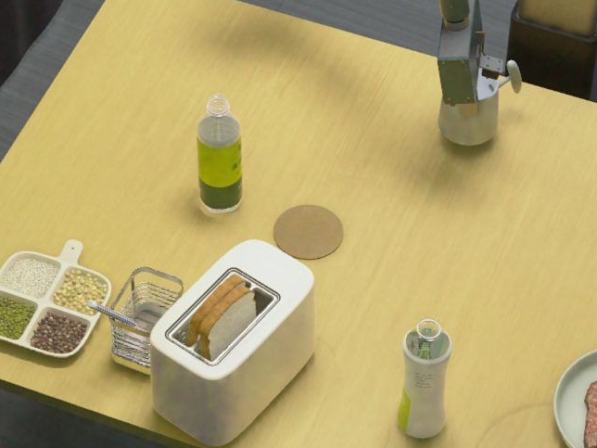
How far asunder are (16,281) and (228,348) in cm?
40.2

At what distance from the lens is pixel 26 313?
3011mm

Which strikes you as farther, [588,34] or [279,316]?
[588,34]

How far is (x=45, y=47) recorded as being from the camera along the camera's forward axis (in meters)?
4.401

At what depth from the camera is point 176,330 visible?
9.233ft

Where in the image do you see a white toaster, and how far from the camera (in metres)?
(276, 352), 2.854 metres

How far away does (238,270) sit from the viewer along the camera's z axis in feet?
9.434

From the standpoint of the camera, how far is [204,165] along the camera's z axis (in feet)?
10.072

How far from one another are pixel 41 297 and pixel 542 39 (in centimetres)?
87.6

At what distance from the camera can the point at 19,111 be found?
4289mm

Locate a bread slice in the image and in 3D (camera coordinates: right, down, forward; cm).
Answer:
(233, 285), at (-8.4, 7.8, 279.7)

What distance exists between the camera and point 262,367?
2.839 m

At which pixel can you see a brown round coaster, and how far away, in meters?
(322,235), 3.119 meters

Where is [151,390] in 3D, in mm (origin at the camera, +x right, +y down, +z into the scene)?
(-195, 220, 2887)

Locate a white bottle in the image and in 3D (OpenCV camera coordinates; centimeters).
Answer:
[428, 380], at (16.7, 20.1, 280.5)

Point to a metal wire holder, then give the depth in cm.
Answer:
(149, 313), 301.7 cm

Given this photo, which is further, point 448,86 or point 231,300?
point 448,86

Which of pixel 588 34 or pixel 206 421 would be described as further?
pixel 588 34

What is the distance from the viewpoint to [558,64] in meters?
3.353

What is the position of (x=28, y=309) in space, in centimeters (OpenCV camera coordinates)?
(-37.4, 11.8, 301.5)

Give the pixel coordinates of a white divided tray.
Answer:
[48,314]

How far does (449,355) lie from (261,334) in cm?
24.2

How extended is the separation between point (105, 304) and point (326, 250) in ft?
1.075
